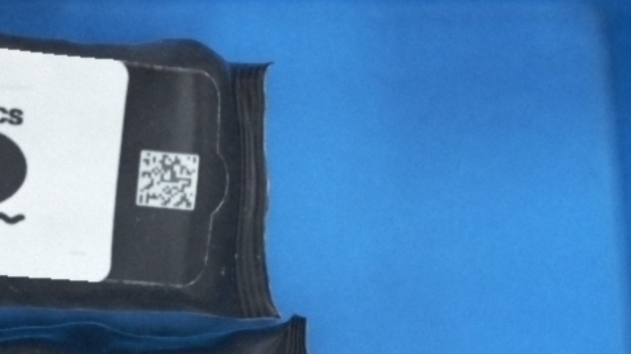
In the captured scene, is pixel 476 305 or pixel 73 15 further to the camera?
pixel 476 305

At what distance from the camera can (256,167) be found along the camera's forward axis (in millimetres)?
186

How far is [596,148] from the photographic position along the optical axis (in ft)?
0.923

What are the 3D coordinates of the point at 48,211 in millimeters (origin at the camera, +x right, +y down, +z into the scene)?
(-63, 8, 165)

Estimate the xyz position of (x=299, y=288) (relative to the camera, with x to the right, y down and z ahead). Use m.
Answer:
(-0.006, 0.039, 0.254)

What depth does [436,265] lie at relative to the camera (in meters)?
0.265

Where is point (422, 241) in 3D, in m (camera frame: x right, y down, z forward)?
(0.038, 0.023, 0.264)

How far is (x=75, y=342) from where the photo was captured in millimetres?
213

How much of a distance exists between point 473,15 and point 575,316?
4.60 inches

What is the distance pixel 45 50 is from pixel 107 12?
0.266 ft

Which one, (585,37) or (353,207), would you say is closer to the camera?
(353,207)

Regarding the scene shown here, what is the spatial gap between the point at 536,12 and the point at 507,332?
11.9 centimetres

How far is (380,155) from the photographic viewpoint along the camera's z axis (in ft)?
0.860

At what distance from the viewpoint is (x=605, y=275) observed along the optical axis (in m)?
0.280

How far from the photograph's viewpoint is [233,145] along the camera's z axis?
0.591ft

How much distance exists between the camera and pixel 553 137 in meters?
0.278

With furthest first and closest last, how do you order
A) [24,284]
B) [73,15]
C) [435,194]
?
[435,194] > [73,15] > [24,284]

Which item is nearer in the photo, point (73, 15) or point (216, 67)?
point (216, 67)

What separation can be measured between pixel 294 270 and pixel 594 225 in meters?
0.115

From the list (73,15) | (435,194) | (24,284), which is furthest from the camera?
(435,194)

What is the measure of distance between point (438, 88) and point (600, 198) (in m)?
0.074

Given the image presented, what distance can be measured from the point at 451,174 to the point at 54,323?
0.484ft

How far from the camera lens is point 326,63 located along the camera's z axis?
25.9cm
